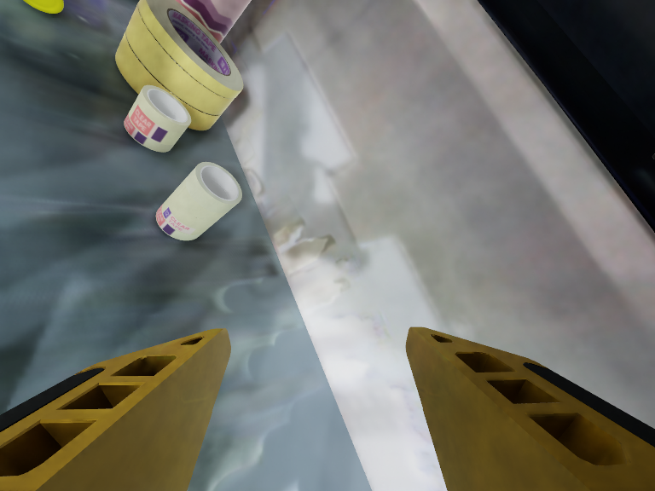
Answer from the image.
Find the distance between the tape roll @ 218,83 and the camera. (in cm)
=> Approximately 27.0 cm.
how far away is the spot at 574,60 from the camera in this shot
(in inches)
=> About 7.4 in.
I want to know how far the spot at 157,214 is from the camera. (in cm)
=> That's 21.7 cm.
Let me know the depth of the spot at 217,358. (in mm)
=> Around 82 mm.
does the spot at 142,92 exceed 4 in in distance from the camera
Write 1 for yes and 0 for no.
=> 1
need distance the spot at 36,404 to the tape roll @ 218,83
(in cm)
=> Roughly 33.4 cm in a straight line.
